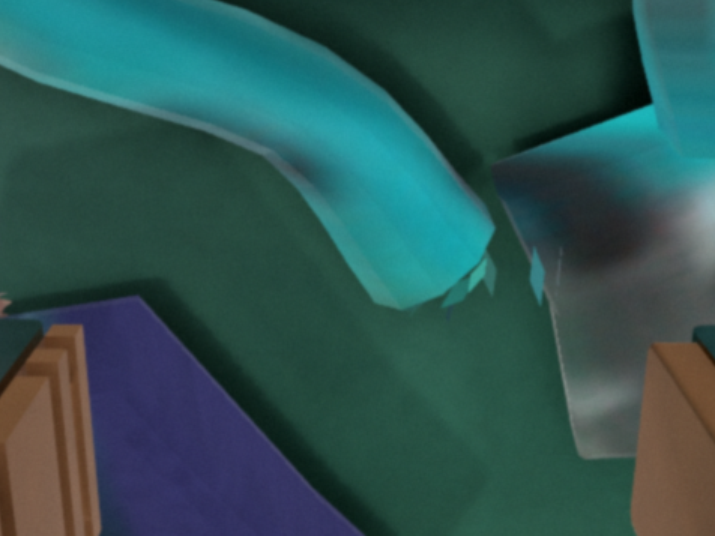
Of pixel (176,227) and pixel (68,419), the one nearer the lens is pixel (68,419).
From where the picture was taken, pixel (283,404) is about 6 inches away.
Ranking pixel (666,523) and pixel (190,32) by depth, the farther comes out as pixel (190,32).
